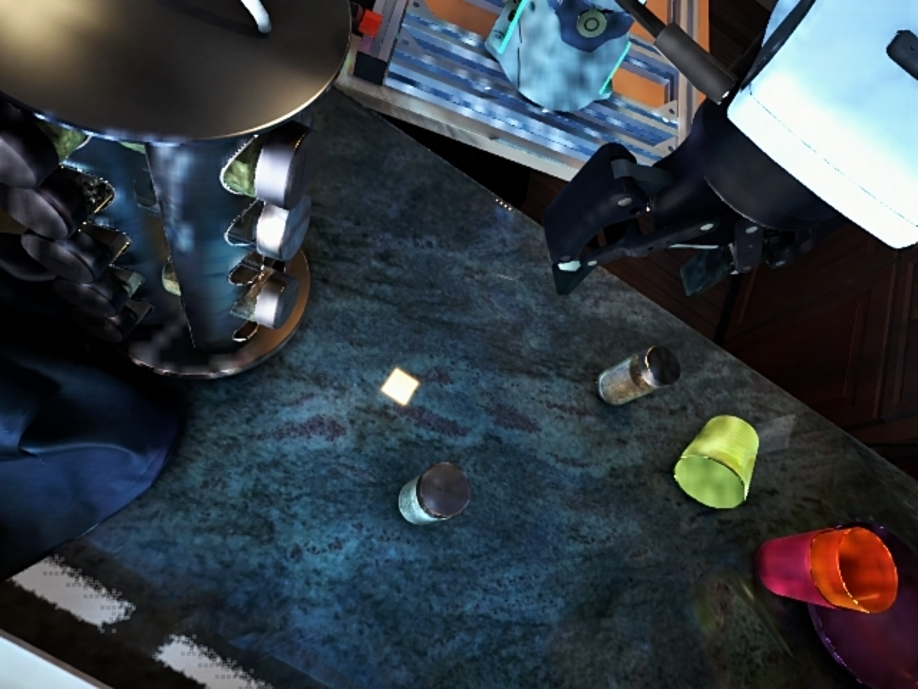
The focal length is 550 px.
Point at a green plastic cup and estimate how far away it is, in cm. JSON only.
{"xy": [733, 451], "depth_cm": 59.7}
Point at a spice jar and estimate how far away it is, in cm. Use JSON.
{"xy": [98, 190], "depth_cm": 30.8}
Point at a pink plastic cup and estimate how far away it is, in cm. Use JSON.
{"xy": [792, 551], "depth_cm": 58.4}
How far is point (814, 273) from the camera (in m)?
1.555
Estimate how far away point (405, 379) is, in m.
0.584
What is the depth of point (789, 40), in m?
0.145
